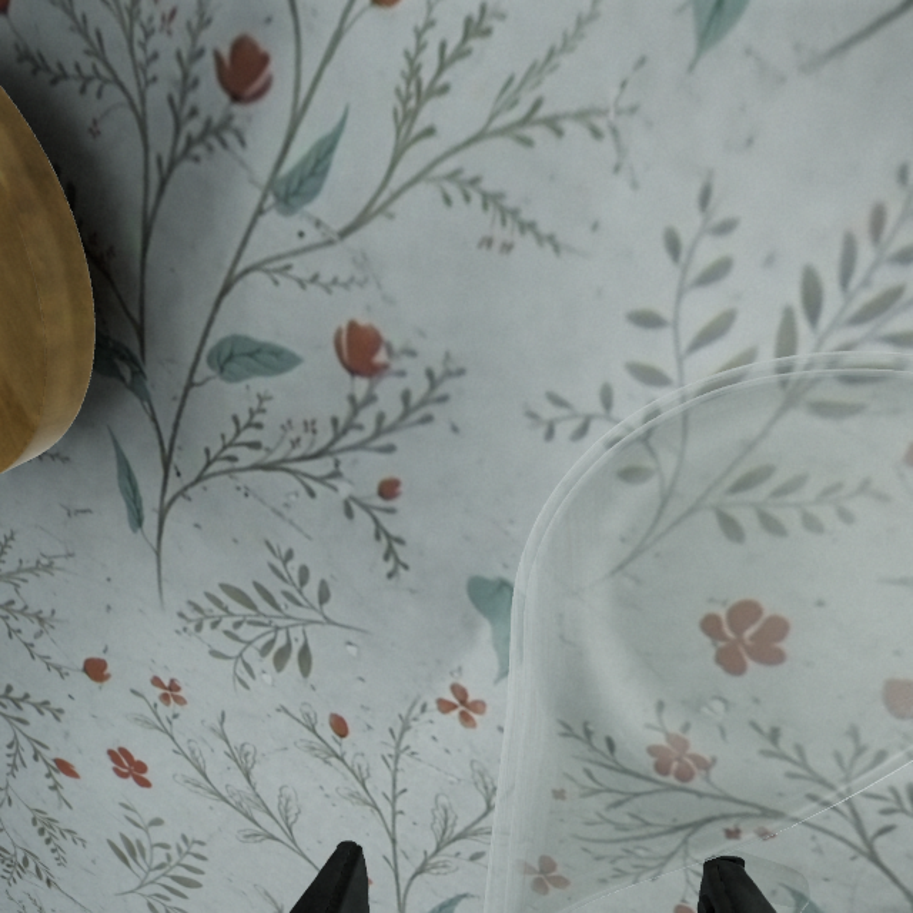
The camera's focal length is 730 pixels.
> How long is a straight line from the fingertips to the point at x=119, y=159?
~0.149 m.
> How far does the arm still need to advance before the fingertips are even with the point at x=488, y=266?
~0.069 m.
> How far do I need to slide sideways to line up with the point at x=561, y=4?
Right: 0.001 m.
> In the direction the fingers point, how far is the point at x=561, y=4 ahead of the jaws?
~0.064 m.
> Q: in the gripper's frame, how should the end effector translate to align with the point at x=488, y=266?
Left: 0.009 m, then up: 0.068 m.
